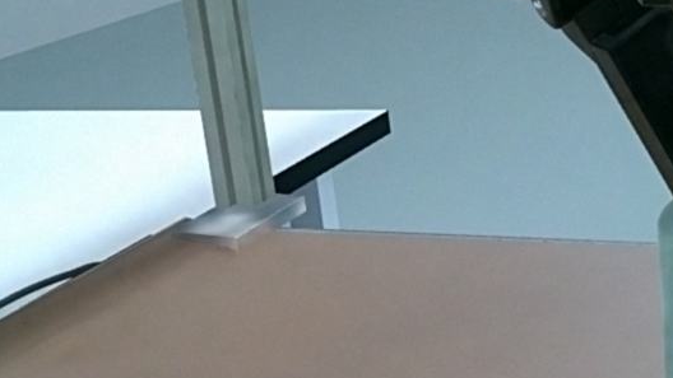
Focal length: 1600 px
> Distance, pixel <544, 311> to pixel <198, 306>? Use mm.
269 mm
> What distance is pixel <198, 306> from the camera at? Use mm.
1207 mm
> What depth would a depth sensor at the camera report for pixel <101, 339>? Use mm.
1160 mm
